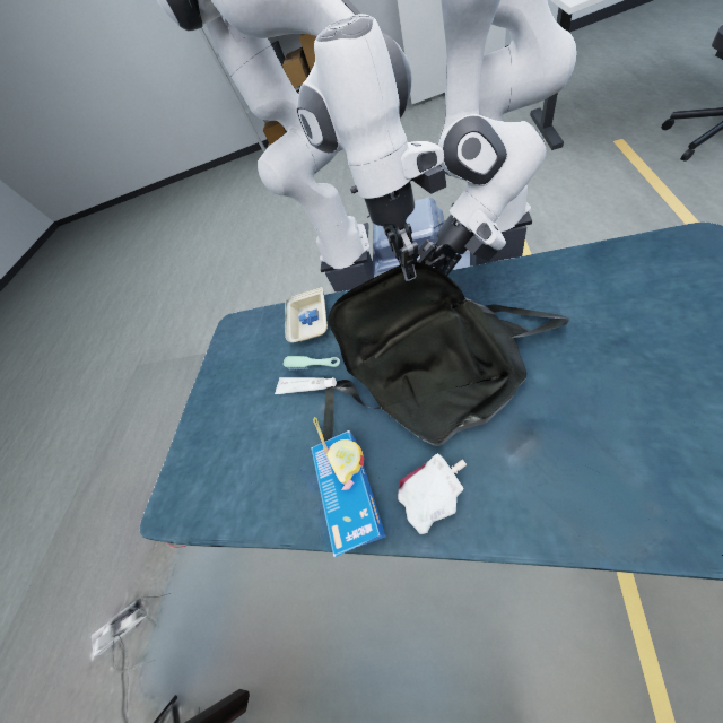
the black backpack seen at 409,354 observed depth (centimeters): 69.2
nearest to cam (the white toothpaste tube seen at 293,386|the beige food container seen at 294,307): white toothpaste tube
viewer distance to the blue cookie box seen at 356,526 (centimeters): 55.8
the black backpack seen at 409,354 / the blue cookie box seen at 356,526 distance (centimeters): 37.0
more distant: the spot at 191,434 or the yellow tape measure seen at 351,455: spot at 191,434
